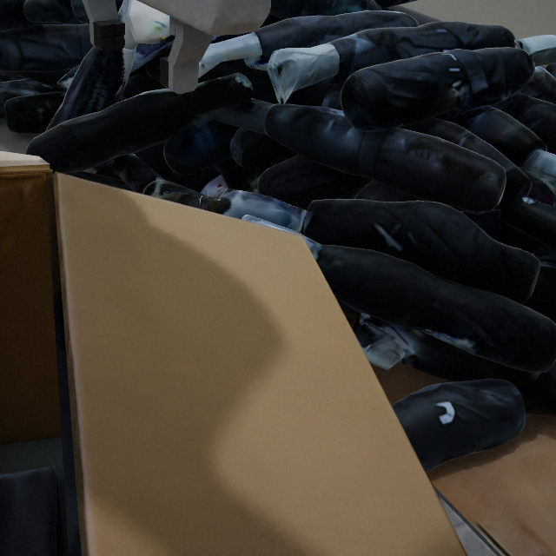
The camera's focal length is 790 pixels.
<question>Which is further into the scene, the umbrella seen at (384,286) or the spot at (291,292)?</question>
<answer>The umbrella seen at (384,286) is the farther one.</answer>
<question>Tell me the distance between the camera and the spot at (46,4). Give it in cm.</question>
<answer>Looks like 92.3 cm.</answer>
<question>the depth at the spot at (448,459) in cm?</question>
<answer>Around 64.4 cm.</answer>
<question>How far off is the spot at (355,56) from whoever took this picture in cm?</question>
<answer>That's 75.8 cm.</answer>
